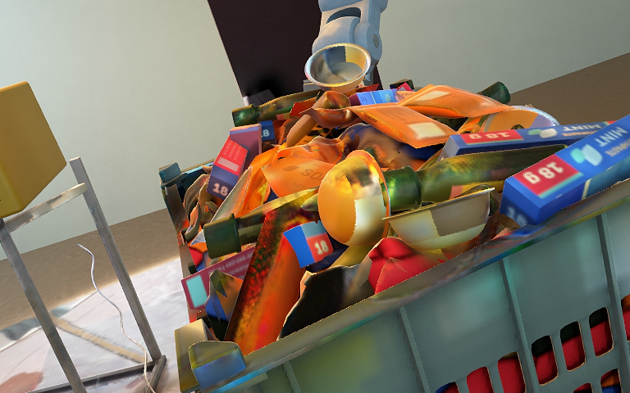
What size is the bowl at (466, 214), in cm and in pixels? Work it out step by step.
Actual size ≈ 4.2 cm
Edge pixels: (398, 236), (488, 212)
Apparent size = √((488 - 398)² + (236 - 212)²) = 93 px
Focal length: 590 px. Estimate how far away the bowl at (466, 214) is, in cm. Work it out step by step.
Depth = focal length × actual size / apparent size = 590 × 4.2 / 93 = 26.6 cm
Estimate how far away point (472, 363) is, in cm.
28.0
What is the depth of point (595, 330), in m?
0.306
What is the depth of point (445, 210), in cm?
25.9
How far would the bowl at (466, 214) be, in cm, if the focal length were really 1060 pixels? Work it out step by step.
Depth = focal length × actual size / apparent size = 1060 × 4.2 / 93 = 47.9 cm
